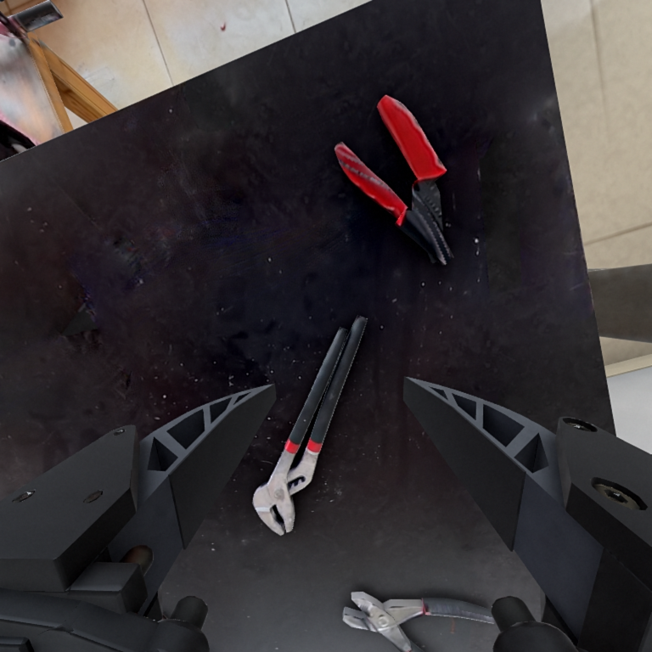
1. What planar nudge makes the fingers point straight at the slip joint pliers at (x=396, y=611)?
right 6.9 cm, down 29.2 cm
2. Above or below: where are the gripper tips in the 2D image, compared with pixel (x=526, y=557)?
above
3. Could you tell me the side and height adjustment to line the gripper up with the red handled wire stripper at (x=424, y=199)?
right 7.5 cm, up 13.6 cm
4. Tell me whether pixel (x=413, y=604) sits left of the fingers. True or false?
false
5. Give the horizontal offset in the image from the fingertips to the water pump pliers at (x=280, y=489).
left 5.7 cm
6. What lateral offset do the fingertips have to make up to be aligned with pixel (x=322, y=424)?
left 1.3 cm
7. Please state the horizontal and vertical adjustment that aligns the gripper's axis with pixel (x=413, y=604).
right 8.9 cm, down 28.4 cm
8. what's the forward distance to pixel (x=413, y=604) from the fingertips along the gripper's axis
5.0 cm
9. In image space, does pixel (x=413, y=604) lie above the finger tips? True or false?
false
